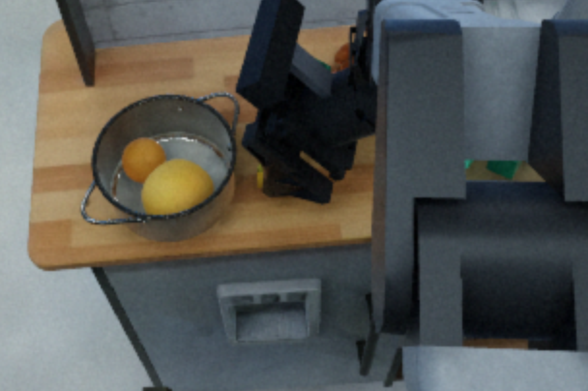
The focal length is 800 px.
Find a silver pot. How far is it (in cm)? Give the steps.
Location: (182, 134)
Opposite edges: (153, 239), (164, 95)
Apparent span = √((164 − 153)² + (239 − 95)²) = 144 px
Physical span ≈ 13.5 cm
Distance from the camera = focal length × physical span ÷ apparent span = 800 × 13.5 ÷ 144 = 75.0 cm
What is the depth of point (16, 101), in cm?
155.4
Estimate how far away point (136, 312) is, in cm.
89.3
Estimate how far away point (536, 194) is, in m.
0.30
